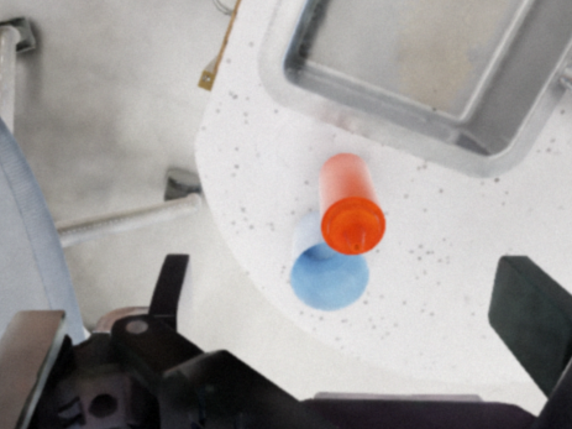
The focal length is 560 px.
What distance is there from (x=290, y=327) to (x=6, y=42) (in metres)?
0.69

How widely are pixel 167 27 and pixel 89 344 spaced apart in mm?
845

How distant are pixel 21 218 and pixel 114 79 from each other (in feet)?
1.50

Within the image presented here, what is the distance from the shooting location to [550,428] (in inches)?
3.24

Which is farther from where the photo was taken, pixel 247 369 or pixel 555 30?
pixel 555 30

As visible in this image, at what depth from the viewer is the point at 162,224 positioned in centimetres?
99.7

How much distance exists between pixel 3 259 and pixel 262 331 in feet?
2.09

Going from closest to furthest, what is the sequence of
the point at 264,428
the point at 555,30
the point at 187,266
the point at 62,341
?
the point at 264,428 → the point at 62,341 → the point at 187,266 → the point at 555,30

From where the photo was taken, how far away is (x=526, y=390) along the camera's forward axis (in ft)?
3.76

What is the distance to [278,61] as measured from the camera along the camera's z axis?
36.0 cm

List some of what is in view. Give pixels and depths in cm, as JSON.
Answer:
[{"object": "red sauce bottle", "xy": [350, 233], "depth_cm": 29.6}]

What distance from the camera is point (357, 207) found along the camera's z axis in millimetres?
302

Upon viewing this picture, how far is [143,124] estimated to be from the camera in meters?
0.93

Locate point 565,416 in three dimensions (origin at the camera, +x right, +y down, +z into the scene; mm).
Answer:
(40, 30, 85)

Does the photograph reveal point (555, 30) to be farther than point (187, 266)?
Yes

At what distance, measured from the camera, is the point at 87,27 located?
87.4cm

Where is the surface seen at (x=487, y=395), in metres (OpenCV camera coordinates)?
(0.398, 0.362, 1.149)

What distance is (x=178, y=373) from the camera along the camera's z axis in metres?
0.09
